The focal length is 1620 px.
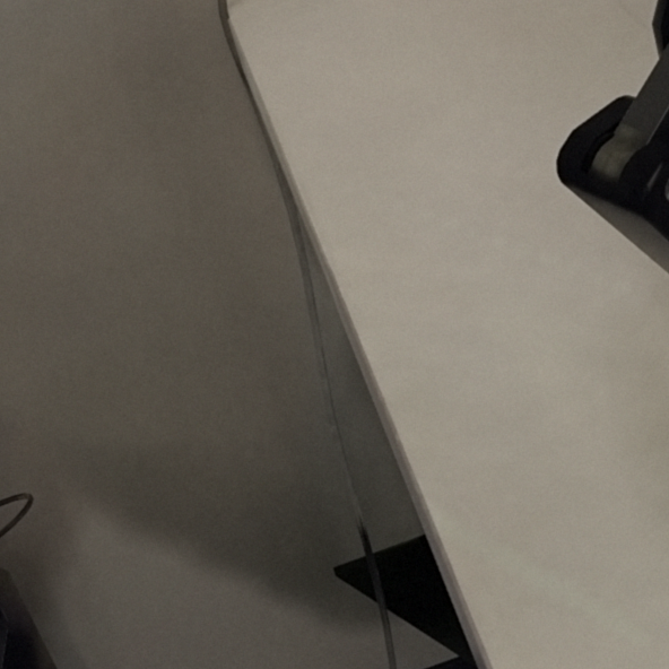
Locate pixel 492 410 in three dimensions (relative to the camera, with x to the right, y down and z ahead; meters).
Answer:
(0.055, 0.026, 0.558)

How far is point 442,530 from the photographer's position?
1.685ft

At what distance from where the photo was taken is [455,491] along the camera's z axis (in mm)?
528

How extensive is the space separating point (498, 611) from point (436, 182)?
266mm

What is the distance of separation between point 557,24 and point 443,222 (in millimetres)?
179

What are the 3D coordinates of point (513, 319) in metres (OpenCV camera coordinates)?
(0.067, -0.006, 0.600)

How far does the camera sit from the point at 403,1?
2.847ft

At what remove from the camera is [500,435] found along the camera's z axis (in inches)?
21.48

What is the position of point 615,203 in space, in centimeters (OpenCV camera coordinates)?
(5.3, -2.4, 30.1)

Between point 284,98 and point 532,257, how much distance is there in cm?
22.0

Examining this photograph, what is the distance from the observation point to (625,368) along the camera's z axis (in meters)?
0.558

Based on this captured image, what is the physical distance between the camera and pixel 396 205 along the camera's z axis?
27.20 inches

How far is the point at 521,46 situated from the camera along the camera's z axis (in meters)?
0.787

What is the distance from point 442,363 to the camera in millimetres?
588

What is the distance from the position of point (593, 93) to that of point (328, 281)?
0.153 m

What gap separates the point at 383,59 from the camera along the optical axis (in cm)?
81.4
